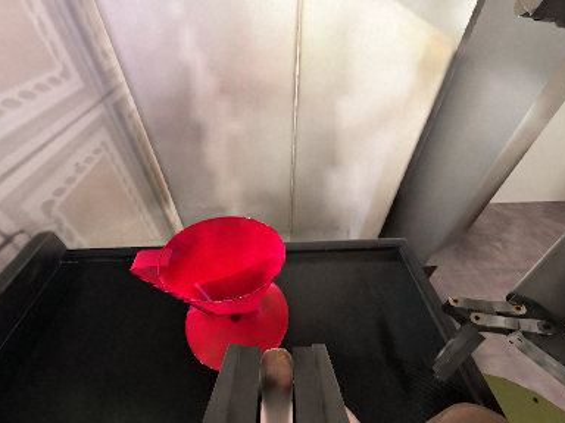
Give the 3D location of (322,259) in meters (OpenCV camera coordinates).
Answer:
(0.063, 0.074, 0.389)

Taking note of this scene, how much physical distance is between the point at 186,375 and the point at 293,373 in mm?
251

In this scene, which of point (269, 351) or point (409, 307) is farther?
point (409, 307)

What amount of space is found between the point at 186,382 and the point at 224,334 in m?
0.059

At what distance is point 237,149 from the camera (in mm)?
663

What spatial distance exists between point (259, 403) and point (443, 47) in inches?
28.47

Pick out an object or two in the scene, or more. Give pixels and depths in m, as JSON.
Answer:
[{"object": "brown handled table knife", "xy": [277, 366], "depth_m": 0.082}, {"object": "red coffee filter holder", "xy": [212, 263], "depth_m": 0.286}]

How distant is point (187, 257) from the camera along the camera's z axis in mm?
263

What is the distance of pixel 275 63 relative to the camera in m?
0.535

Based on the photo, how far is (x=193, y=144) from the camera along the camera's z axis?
64.1 centimetres

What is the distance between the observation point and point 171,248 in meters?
0.245

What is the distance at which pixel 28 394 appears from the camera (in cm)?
25.7

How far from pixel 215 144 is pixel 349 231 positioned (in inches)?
22.79

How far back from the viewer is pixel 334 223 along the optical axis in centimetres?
91.1

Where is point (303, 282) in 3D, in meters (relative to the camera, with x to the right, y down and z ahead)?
(0.031, 0.102, 0.359)

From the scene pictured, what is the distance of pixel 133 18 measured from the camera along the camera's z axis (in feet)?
1.499

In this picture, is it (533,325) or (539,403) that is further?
(539,403)

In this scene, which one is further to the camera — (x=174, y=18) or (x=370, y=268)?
(x=174, y=18)
